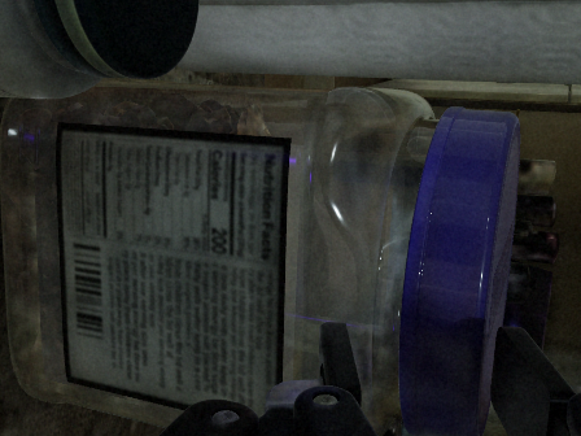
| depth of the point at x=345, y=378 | 13.2 cm |
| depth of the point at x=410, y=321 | 17.8 cm |
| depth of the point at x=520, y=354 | 14.5 cm |
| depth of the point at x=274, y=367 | 19.7 cm |
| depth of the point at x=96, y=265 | 21.7 cm |
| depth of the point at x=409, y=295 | 17.7 cm |
